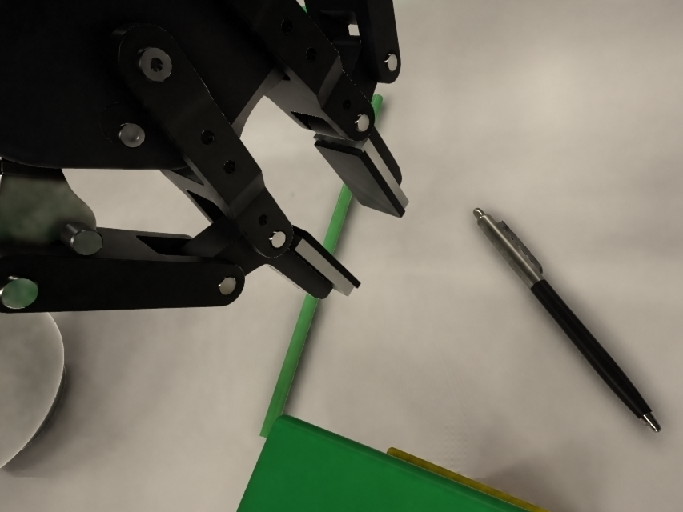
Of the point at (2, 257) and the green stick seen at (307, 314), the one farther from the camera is the green stick seen at (307, 314).
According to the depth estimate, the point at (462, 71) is 33 cm from the camera.
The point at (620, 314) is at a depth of 21 cm.
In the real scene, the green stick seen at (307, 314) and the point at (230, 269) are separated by 16 cm, point to point.
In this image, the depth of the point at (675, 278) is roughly 21 cm.
